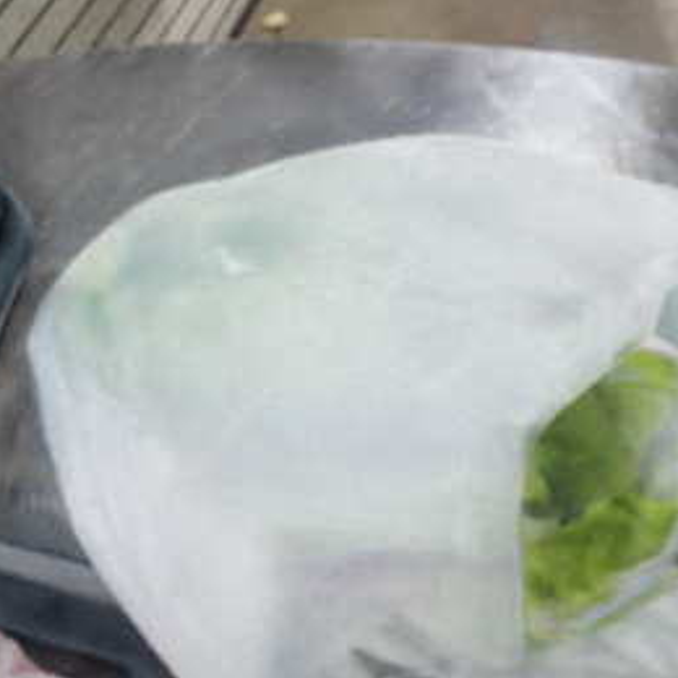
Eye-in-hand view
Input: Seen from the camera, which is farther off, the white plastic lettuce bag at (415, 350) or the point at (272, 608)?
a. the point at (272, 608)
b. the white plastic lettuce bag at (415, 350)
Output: a
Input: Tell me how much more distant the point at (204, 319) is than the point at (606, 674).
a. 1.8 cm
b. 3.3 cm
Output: b
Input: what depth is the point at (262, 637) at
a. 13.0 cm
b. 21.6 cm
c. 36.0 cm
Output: b
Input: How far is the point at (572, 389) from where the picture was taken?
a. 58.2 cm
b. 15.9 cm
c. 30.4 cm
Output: b
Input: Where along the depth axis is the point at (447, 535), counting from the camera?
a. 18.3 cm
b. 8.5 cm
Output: a
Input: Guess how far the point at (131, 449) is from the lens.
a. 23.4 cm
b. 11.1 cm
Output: a
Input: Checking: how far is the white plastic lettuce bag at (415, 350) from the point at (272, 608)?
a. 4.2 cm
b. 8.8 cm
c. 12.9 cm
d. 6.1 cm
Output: b
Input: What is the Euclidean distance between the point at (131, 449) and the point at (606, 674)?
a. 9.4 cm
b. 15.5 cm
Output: b
